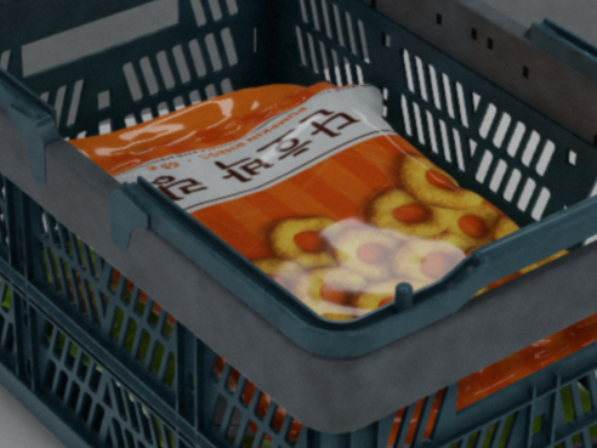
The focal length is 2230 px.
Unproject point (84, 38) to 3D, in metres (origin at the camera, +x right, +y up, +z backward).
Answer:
(-0.258, 0.223, -2.689)

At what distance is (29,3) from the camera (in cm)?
94.9

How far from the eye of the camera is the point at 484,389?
828 mm

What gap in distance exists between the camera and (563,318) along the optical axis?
2.583 feet

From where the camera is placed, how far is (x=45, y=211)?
2.851ft

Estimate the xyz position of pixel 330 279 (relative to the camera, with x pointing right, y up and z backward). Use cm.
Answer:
(1.2, -2.1, -85.3)

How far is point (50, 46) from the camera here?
2.671 meters

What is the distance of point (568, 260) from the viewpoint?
774 millimetres

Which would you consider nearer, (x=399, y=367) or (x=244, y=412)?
(x=399, y=367)

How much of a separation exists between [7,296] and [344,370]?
0.249m

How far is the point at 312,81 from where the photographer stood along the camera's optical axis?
103.2cm

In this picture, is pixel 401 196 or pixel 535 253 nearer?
pixel 535 253

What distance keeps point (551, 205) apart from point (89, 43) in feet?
5.931

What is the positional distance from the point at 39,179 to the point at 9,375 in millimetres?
132

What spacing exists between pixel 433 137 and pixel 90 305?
310 millimetres

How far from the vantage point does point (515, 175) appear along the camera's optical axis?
1.100m

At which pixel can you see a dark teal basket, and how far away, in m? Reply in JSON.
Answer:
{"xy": [362, 378], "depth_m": 0.731}

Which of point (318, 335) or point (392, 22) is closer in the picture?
point (318, 335)
